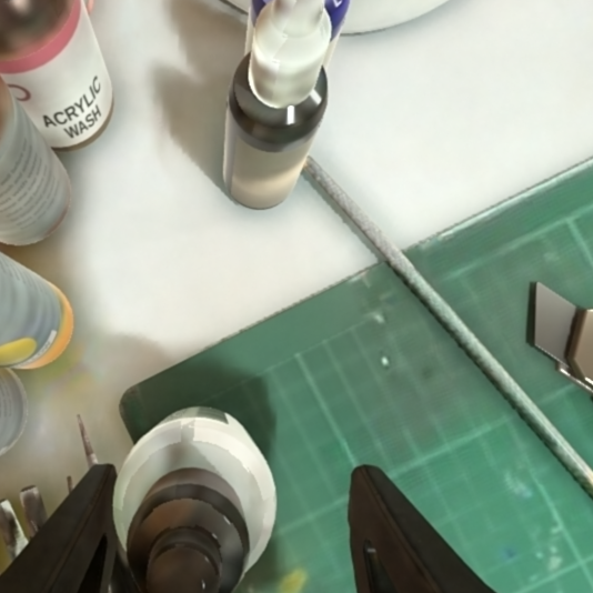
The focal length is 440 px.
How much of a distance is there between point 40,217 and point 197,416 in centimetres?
8.4

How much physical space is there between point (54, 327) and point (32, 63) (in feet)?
0.224

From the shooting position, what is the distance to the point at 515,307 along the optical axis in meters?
0.165

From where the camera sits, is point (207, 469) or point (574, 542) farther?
point (574, 542)

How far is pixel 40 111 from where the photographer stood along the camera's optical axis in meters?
0.123

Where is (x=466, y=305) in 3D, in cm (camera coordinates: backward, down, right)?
(-16.2, 0.6, 5.2)

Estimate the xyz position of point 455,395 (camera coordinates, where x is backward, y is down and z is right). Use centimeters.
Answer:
(-15.5, 3.5, 4.9)

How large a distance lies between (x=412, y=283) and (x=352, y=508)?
79 millimetres

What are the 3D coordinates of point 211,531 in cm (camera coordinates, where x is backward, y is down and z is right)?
(-5.8, 3.4, -1.3)

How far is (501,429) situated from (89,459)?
5.26 inches

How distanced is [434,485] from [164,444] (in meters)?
0.101

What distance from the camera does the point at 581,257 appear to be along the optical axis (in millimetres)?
173

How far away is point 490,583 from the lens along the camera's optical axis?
146 mm

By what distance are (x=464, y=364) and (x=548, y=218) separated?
5.7 centimetres

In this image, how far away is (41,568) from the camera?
56 millimetres

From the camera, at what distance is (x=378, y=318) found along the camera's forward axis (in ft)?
0.510

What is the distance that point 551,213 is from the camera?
17.4cm

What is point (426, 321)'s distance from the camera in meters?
0.158

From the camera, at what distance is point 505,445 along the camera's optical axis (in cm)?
15.5
